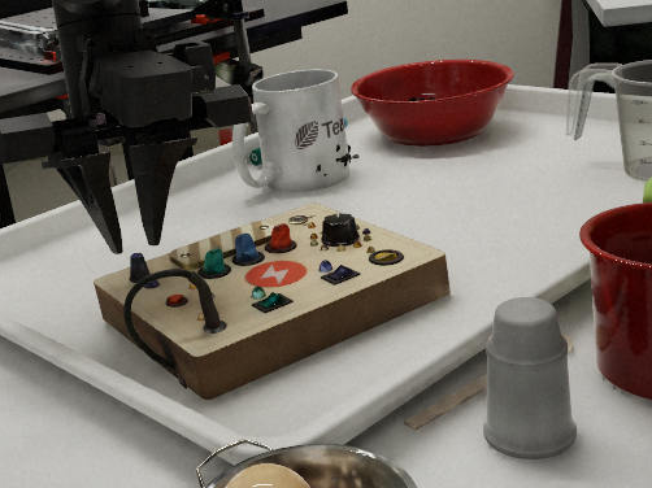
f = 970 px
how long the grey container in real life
about 3.1 inches
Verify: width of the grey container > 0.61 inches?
yes
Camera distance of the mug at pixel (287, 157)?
about 34.7 inches
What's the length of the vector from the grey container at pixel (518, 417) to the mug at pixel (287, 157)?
about 17.3 inches
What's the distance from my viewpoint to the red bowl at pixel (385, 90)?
about 41.4 inches
